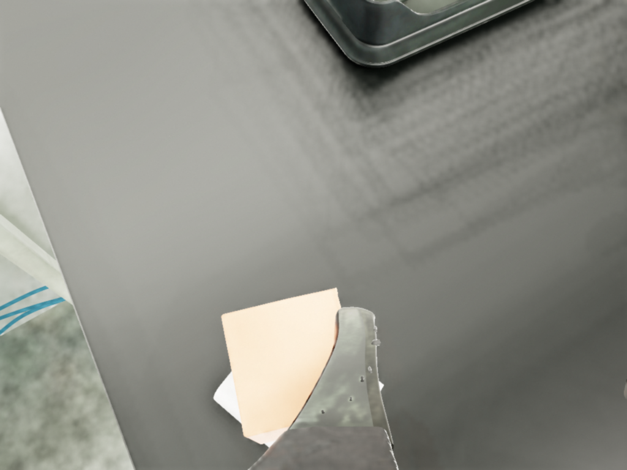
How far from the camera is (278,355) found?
15.5 centimetres

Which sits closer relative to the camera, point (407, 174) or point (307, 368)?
point (307, 368)

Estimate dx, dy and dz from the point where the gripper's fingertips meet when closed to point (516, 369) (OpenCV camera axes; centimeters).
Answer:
(4.8, 3.4, 11.9)

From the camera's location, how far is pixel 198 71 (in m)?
0.311

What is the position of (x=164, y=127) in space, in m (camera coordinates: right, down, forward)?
(-0.080, -0.058, 0.297)

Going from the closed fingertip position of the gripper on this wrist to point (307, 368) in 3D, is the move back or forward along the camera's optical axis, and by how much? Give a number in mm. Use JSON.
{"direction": "forward", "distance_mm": 33}

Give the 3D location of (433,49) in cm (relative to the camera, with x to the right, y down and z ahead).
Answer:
(6.8, -10.5, 31.2)

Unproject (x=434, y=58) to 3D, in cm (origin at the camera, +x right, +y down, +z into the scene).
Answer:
(6.8, -9.9, 30.9)

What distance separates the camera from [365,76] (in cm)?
30.6

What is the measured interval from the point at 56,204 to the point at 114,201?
3.0 centimetres

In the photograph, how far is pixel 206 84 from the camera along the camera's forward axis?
0.307 m

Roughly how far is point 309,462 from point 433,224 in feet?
0.709

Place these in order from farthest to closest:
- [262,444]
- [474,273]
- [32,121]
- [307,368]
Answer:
[32,121], [474,273], [262,444], [307,368]

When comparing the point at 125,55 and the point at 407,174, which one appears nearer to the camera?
the point at 407,174

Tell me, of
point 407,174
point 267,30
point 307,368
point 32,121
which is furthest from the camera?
point 267,30

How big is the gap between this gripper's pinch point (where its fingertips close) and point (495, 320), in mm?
135

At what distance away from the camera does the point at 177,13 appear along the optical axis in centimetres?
32.9

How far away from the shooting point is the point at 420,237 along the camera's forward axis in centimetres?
26.6

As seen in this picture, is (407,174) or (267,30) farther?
(267,30)

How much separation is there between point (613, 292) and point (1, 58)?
34.9 cm

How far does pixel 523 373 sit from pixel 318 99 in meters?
0.171

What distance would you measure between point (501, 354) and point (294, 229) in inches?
4.35

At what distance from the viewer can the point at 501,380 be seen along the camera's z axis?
0.238 metres

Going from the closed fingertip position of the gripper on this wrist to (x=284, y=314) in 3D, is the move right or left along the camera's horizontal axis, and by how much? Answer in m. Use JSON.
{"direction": "left", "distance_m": 0.048}

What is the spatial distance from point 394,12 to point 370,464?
25.9cm

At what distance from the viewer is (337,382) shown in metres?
0.087

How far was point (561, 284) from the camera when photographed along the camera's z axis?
0.833 ft
